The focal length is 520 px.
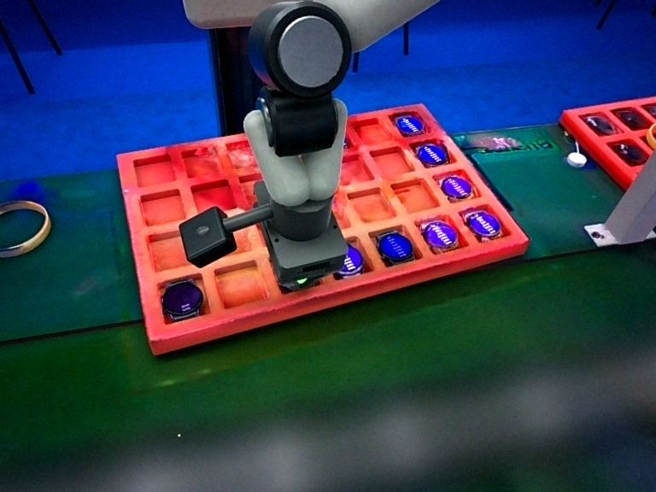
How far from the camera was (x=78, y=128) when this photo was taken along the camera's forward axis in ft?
6.303

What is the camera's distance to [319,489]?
0.458 meters

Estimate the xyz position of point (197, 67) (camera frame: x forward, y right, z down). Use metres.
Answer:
(2.242, -0.560, -0.769)

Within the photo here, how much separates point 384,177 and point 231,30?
0.340m

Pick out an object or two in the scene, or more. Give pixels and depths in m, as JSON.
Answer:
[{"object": "red tray", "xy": [567, 119], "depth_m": 0.807}, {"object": "dark round smartwatch", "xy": [173, 302], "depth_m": 0.539}, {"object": "beige tape roll", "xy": [36, 206], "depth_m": 0.636}]

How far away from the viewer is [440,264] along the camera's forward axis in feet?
1.946

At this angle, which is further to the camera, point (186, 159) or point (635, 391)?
point (186, 159)

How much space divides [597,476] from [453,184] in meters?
0.366

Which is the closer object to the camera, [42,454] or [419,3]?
[419,3]

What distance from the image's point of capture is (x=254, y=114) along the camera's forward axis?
1.336ft

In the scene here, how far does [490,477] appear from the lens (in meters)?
0.474

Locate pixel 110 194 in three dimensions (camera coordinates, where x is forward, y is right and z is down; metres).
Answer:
(0.670, -0.279, -0.066)

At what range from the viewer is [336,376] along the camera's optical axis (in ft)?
1.740

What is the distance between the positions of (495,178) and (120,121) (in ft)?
5.369

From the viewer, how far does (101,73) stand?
2165 millimetres

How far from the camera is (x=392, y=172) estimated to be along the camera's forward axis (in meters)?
0.712

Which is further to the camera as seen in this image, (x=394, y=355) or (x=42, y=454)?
(x=394, y=355)

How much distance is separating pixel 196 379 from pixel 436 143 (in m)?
0.465
